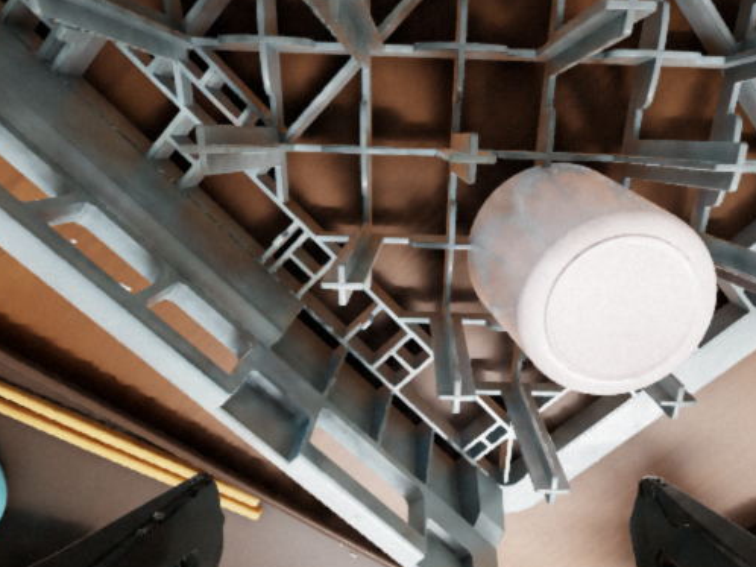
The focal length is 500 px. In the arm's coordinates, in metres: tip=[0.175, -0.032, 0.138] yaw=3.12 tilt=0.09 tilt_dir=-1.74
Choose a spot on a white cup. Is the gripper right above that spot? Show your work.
White cup: at (551, 260)
Spot straight below the gripper: (420, 283)
Error right in the picture: about 0.035 m
Error up in the picture: about 0.035 m
Picture right, in the arm's axes = (cos(yaw), sin(yaw)) = (cos(3.12), sin(3.12)) = (-1.000, 0.022)
Picture up, in the arm's axes = (-sin(yaw), cos(yaw)) = (-0.022, -1.000)
Move = error right * picture right + error up * picture up = 0.035 * (-1.000, 0.022) + 0.035 * (-0.022, -1.000) = (-0.036, -0.034) m
Target = tip + move = (0.175, -0.032) + (-0.036, -0.034) = (0.139, -0.066) m
Length of the move = sqrt((-0.036)^2 + (-0.034)^2) = 0.050 m
Lined up (within 0.02 m)? 0.050 >= 0.02, so no
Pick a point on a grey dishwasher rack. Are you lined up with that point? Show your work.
Grey dishwasher rack: at (100, 177)
Spot straight below the gripper: (420, 283)
Error right in the picture: about -0.116 m
Error up in the picture: about 0.052 m
Picture right, in the arm's axes = (cos(yaw), sin(yaw)) = (cos(3.12), sin(3.12)) = (-1.000, 0.022)
Picture up, in the arm's axes = (-sin(yaw), cos(yaw)) = (-0.022, -1.000)
Move = error right * picture right + error up * picture up = -0.116 * (-1.000, 0.022) + 0.052 * (-0.022, -1.000) = (0.115, -0.055) m
Target = tip + move = (0.175, -0.032) + (0.115, -0.055) = (0.290, -0.087) m
Length of the move = sqrt(0.115^2 + (-0.055)^2) = 0.127 m
Lined up (within 0.02 m)? 0.127 >= 0.02, so no
